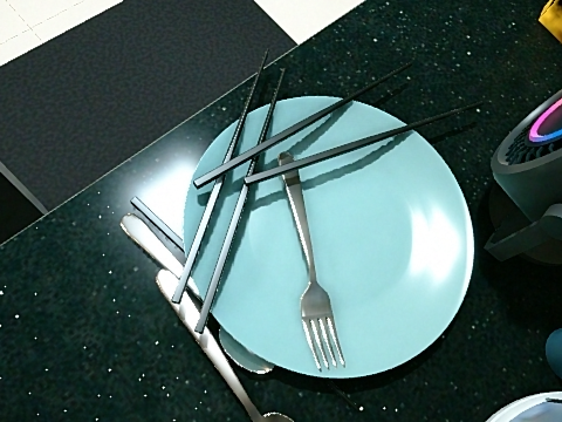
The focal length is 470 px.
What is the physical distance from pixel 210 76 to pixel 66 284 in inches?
46.59

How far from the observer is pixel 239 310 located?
34.9 cm

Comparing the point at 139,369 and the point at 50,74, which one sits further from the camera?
the point at 50,74

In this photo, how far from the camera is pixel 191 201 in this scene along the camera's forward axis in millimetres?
369

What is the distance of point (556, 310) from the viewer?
394 millimetres

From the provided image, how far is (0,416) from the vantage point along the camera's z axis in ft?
1.048

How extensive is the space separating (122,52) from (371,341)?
1350 millimetres

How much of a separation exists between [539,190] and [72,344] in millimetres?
342

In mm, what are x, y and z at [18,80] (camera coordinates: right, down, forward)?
(-765, -380, 1360)

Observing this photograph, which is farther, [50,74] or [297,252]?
[50,74]

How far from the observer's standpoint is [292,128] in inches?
15.34

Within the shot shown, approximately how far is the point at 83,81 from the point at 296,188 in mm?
1216

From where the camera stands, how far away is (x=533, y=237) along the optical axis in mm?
329

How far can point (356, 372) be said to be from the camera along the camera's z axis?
1.103 feet

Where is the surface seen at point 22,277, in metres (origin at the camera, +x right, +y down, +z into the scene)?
(-0.196, 0.050, 0.354)

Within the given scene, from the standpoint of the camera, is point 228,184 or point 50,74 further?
point 50,74

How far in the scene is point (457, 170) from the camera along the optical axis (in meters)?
0.432
